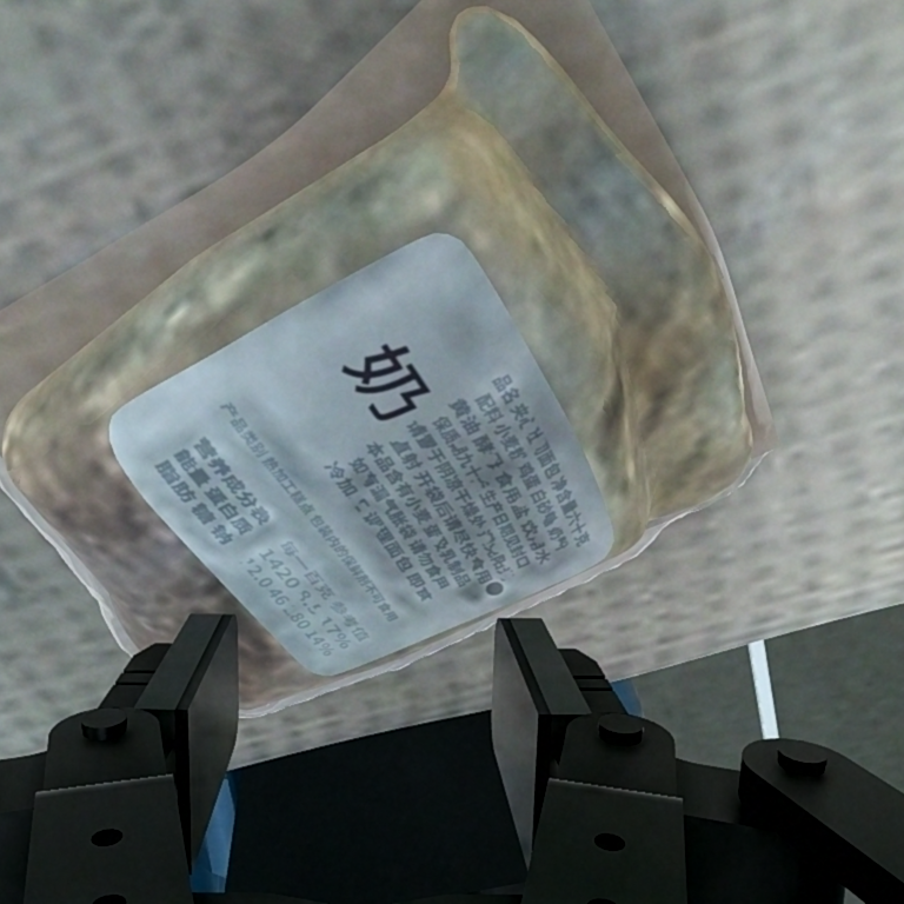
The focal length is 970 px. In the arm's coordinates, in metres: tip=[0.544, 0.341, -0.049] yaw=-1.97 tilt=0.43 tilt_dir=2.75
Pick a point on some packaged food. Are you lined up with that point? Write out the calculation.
Packaged food: pixel (373, 463)
Going straight down, the gripper lands at: (367, 564)
Gap right in the image ≈ 0.001 m
Gap up in the image ≈ 0.023 m
Image right, in the arm's axes = (cos(yaw), sin(yaw)) = (cos(-1.97), sin(-1.97)) = (-0.389, -0.921)
Image up, in the arm's axes = (-sin(yaw), cos(yaw)) = (0.921, -0.389)
Move = gap right × image right + gap up × image up = 0.001 × (-0.389, -0.921) + 0.023 × (0.921, -0.389) = (0.021, -0.010) m
New position = tip + move = (0.544, 0.341) + (0.021, -0.010) = (0.565, 0.331) m
Length of the move = √(0.021² + (-0.010)²) = 0.023 m
Lined up (within 0.02 m)? 0.023 ≥ 0.02, so no
